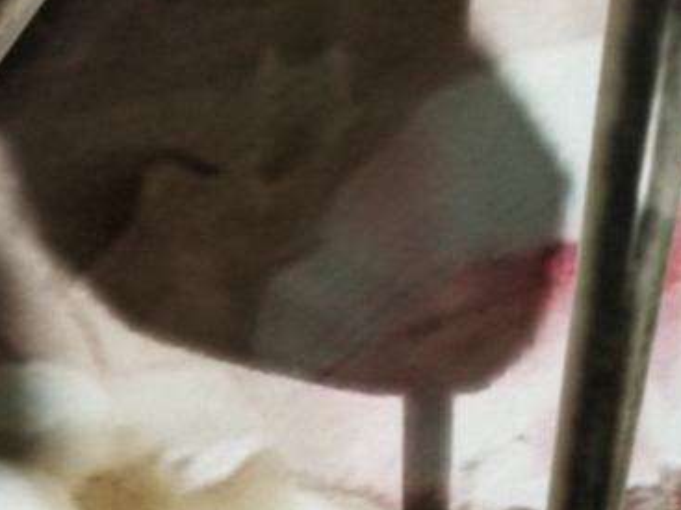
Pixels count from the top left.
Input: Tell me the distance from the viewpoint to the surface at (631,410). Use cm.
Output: About 6.4cm.
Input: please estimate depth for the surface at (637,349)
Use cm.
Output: About 6.1cm.
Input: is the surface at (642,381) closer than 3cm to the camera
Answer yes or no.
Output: No.
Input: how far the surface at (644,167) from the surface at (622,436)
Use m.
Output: About 0.027m.
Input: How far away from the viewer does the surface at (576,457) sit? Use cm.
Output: About 6.7cm.
